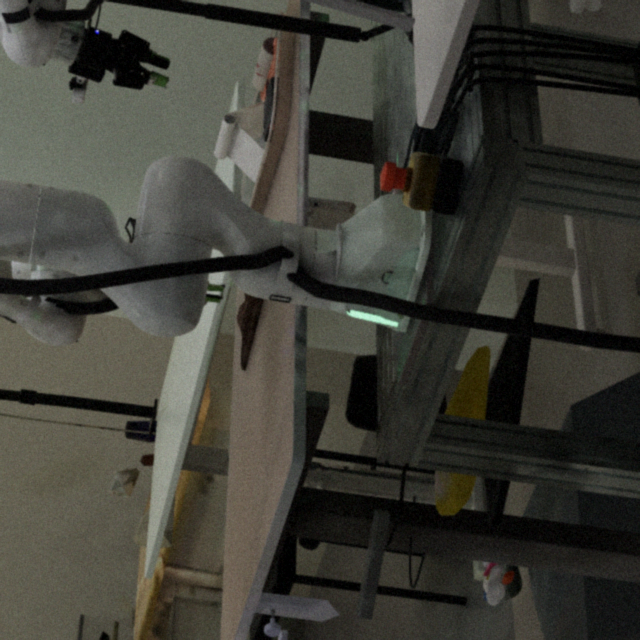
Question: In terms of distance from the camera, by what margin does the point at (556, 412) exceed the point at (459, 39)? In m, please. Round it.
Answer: 2.4

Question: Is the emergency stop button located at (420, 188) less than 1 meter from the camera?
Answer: No

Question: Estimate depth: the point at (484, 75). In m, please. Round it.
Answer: 2.5

